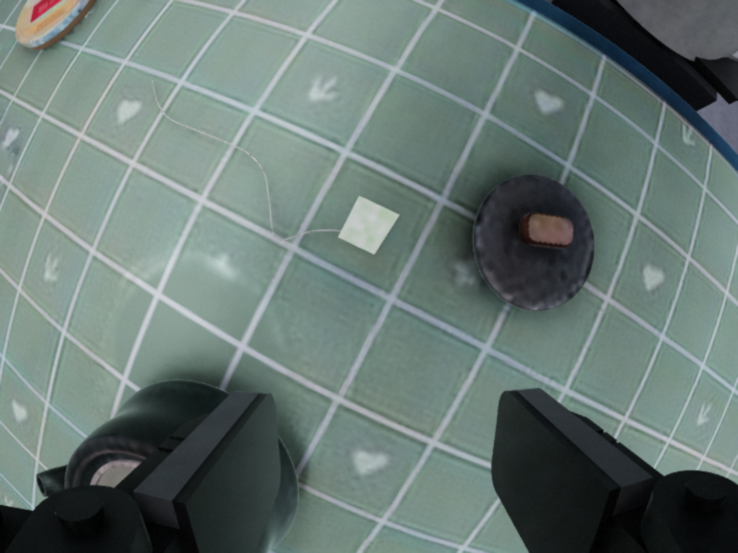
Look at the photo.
Query: distance from camera to the teapot lid at (536, 273)? Roughly is fine. Don't use digits.
Result: fifteen centimetres
Query: What is the distance between the camera and the spot at (664, 235)? Roughly is fine. Don't use digits.
Result: seventeen centimetres
Query: Which one is less deep in the scene, the spot at (583, 13) or the spot at (477, 206)?
Result: the spot at (477, 206)
Query: Depth reading at the tea bag tag at (373, 220)? Roughly is fine. Don't use digits.
Result: sixteen centimetres
Query: how far away is the teapot lid at (536, 273) from the tea bag tag at (373, 220)
Roughly is fine. Don't use digits.
Result: seven centimetres
